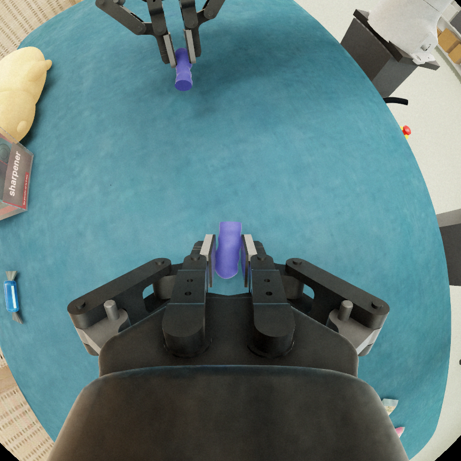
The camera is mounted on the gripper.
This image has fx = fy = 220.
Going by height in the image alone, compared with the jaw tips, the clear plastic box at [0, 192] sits higher.
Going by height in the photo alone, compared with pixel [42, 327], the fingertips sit higher.
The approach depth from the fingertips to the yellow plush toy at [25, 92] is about 9 centimetres.
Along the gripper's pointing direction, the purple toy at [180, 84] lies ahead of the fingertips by 6 centimetres.
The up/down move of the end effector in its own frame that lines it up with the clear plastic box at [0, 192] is 5 centimetres up.
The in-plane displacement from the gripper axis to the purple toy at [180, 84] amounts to 4 centimetres left and 14 centimetres up.
